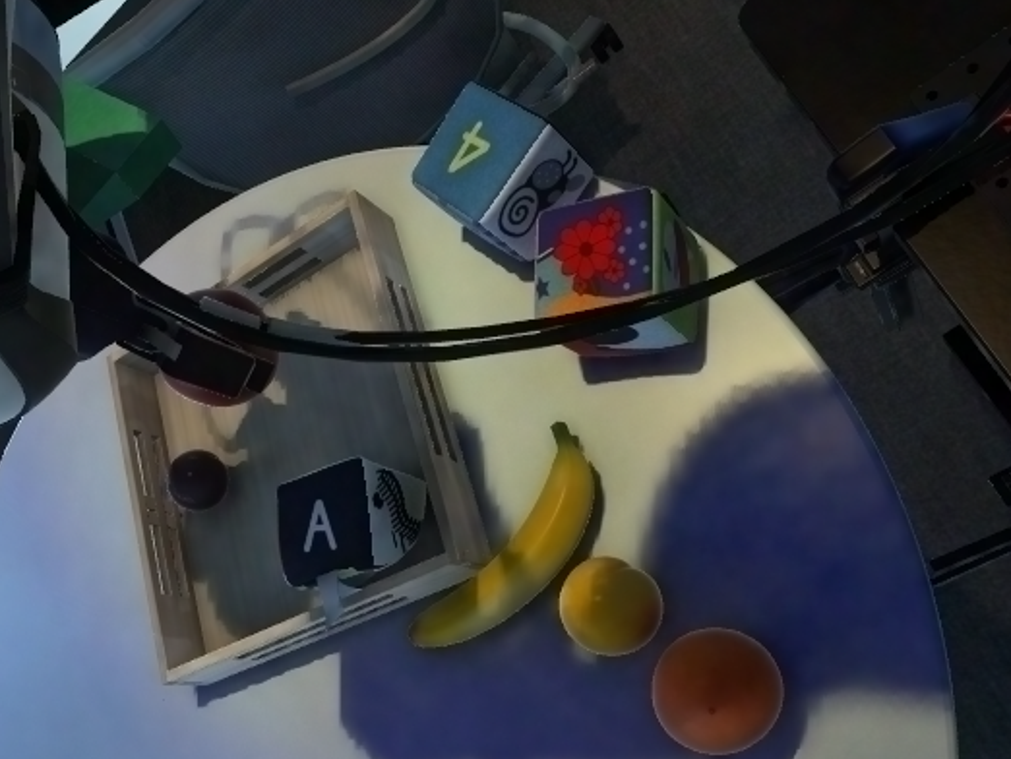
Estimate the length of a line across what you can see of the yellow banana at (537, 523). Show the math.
True span ≈ 15.3 cm
Edge pixels: (452, 644), (584, 457)
Span in the image = sqrt((584 - 452)^2 + (644 - 457)^2) = 229 px
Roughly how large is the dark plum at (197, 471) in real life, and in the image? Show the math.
True span ≈ 5.0 cm
Edge pixels: (197, 449), (197, 511)
Span in the image = 511 - 449 = 62 px
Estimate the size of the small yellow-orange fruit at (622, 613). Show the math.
True span ≈ 6.1 cm
Edge pixels: (563, 584), (656, 630)
Span in the image = sqrt((656 - 563)^2 + (630 - 584)^2) = 104 px
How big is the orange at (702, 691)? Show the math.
True span ≈ 6.7 cm
Edge pixels: (652, 691), (782, 691)
Span in the image = 782 - 652 = 130 px
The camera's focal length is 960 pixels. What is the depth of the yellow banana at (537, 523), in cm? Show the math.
Distance = focal length * true span / span in the image = 960 * 15.3 / 229 = 64.1 cm
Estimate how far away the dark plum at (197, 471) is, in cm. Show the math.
Distance = focal length * true span / span in the image = 960 * 5.0 / 62 = 77.4 cm
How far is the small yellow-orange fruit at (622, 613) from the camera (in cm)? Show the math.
Distance = focal length * true span / span in the image = 960 * 6.1 / 104 = 56.3 cm
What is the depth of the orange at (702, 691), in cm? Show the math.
Distance = focal length * true span / span in the image = 960 * 6.7 / 130 = 49.5 cm
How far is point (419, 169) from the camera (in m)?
0.647
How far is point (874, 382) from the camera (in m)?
1.532
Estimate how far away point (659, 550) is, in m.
0.605
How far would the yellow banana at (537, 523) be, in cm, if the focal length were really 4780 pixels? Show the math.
Distance = focal length * true span / span in the image = 4780 * 15.3 / 229 = 319.4 cm
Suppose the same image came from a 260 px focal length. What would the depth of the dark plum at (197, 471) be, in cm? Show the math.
Distance = focal length * true span / span in the image = 260 * 5.0 / 62 = 21.0 cm
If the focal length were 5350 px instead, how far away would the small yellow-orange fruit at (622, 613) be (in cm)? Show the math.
Distance = focal length * true span / span in the image = 5350 * 6.1 / 104 = 313.8 cm
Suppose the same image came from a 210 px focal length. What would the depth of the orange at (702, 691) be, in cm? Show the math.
Distance = focal length * true span / span in the image = 210 * 6.7 / 130 = 10.8 cm
